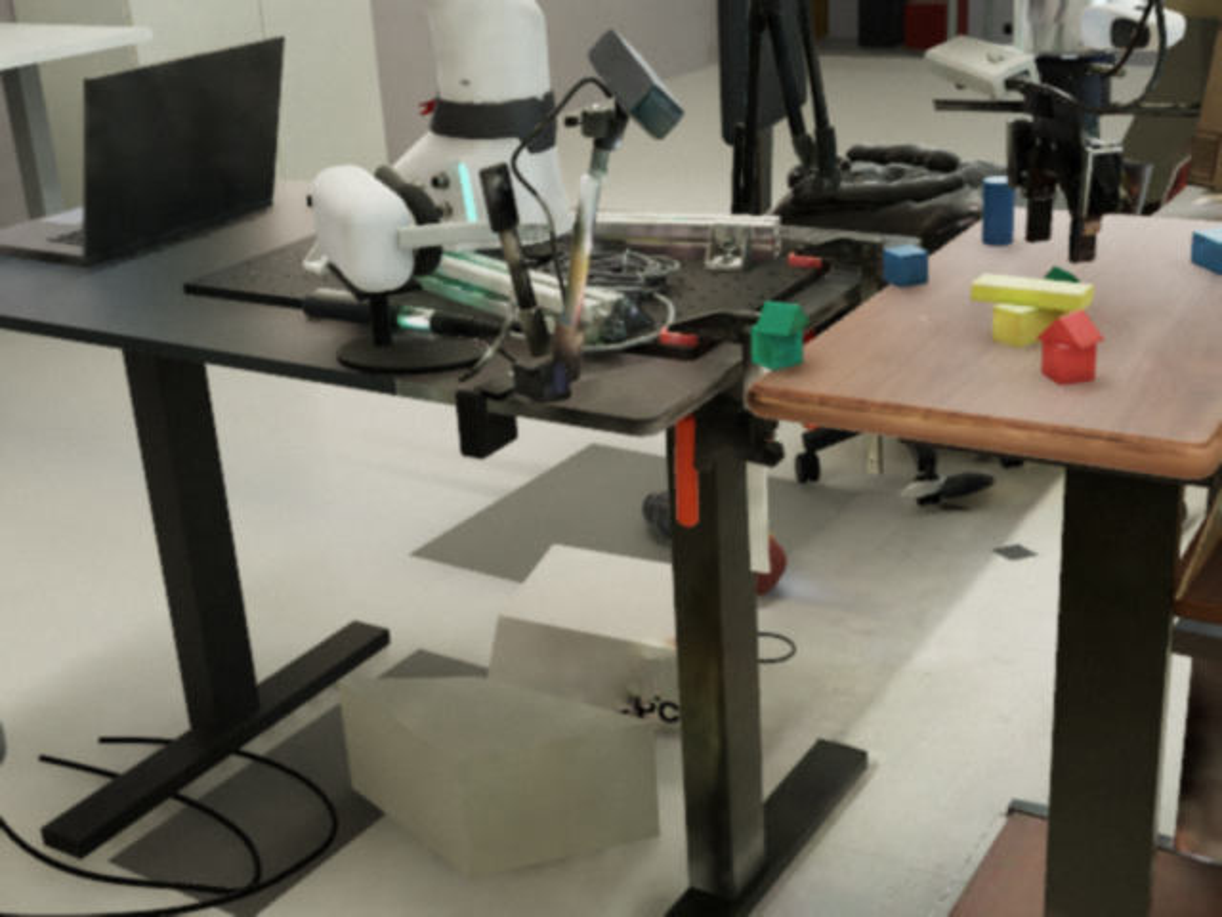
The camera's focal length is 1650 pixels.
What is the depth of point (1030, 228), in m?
1.44
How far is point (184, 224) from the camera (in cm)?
197.7
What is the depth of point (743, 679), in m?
1.75
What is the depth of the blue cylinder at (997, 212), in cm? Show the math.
Actual size: about 6.6 cm
Opposite edges: (996, 246), (999, 176)
Apparent size = sqrt((999 - 996)^2 + (246 - 176)^2) = 70 px
Depth = focal length * actual size / apparent size = 1650 * 6.6 / 70 = 155.6 cm
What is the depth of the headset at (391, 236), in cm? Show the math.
Actual size: about 10.2 cm
Opposite edges: (360, 289), (420, 187)
Apparent size = sqrt((420 - 360)^2 + (289 - 187)^2) = 118 px
Depth = focal length * actual size / apparent size = 1650 * 10.2 / 118 = 142.6 cm
